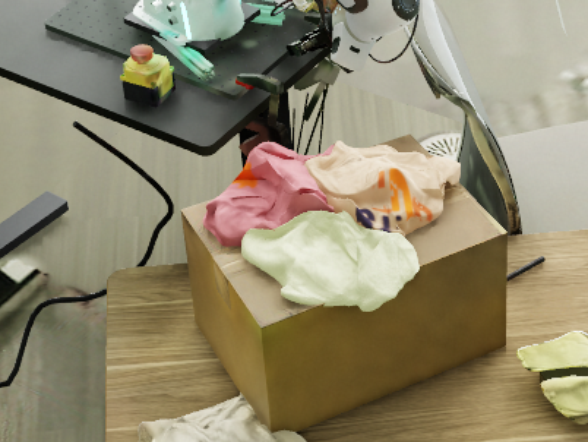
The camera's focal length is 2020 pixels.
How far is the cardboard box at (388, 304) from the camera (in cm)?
365.9
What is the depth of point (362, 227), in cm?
344.1
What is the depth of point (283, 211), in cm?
346.8
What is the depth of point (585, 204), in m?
4.126
